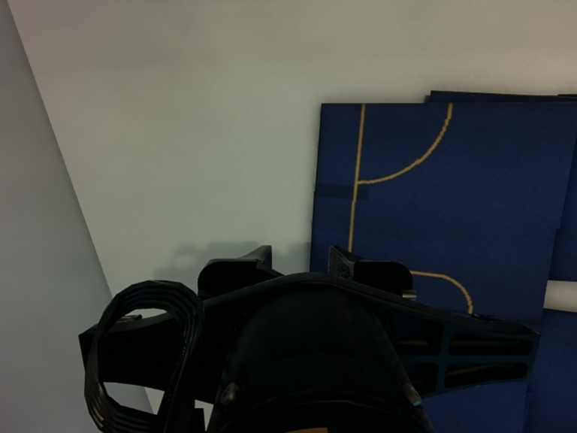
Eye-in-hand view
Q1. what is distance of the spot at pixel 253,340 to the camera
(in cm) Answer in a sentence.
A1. Seen from the camera, the spot at pixel 253,340 lies at a depth of 8.6 cm.

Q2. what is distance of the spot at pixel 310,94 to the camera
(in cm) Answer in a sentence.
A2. Seen from the camera, the spot at pixel 310,94 lies at a depth of 23.2 cm.

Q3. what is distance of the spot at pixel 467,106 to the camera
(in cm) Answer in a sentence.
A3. Seen from the camera, the spot at pixel 467,106 lies at a depth of 19.8 cm.

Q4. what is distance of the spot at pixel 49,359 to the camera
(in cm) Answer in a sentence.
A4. Seen from the camera, the spot at pixel 49,359 lies at a depth of 25.2 cm.

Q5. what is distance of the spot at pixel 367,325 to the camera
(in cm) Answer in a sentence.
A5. Seen from the camera, the spot at pixel 367,325 lies at a depth of 9.1 cm.

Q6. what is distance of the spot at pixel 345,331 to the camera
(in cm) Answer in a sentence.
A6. Seen from the camera, the spot at pixel 345,331 lies at a depth of 8.2 cm.

